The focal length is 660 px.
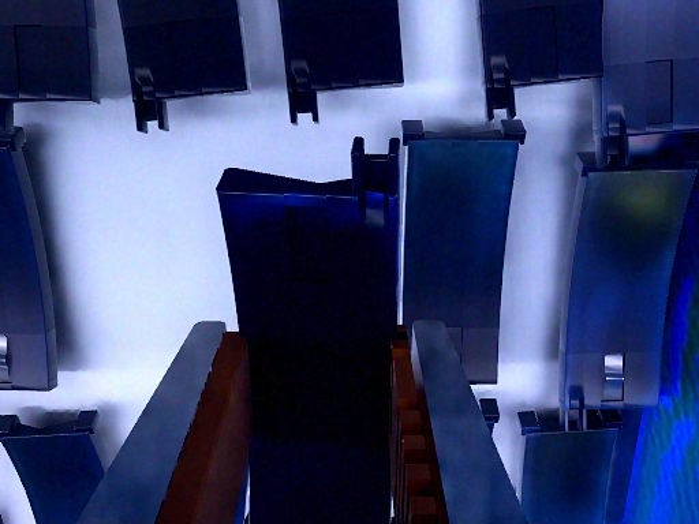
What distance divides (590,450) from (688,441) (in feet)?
0.065

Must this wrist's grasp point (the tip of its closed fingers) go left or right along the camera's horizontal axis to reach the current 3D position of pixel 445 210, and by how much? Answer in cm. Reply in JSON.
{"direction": "right", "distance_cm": 2.2}

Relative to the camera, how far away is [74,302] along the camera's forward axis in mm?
135

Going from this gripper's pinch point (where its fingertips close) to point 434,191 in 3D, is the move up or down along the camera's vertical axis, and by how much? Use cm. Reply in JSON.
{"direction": "up", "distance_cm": 2.8}

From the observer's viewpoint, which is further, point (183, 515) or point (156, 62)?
point (156, 62)

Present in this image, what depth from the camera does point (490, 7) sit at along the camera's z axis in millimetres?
106

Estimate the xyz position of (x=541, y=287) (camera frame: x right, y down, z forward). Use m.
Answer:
(0.039, 0.005, 0.134)

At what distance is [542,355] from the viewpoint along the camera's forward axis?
0.140 m

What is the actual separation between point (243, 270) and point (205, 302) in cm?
6.2

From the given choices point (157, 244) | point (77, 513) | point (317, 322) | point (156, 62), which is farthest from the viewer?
point (77, 513)

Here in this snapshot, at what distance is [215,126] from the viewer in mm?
121

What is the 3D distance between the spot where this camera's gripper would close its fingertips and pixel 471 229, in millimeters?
50

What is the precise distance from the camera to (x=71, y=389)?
0.471ft

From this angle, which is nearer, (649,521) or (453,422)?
(453,422)

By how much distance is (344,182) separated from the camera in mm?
70

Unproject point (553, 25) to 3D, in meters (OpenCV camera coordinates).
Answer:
(0.033, -0.039, 0.107)

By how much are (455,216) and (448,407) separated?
0.197 ft

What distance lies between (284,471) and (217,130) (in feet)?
0.210

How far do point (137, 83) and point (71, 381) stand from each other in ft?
0.229

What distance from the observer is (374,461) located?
0.281 ft

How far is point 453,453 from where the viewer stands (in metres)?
0.060

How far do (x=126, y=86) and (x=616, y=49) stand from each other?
8.5cm

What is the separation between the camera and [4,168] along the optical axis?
0.116 meters

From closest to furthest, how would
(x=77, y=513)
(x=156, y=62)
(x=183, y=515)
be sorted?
1. (x=183, y=515)
2. (x=156, y=62)
3. (x=77, y=513)

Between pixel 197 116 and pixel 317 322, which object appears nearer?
pixel 317 322

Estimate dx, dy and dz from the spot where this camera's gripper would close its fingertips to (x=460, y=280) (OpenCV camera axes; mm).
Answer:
(25, -11, 41)

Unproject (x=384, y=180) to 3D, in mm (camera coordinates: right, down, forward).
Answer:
(4, -9, 69)
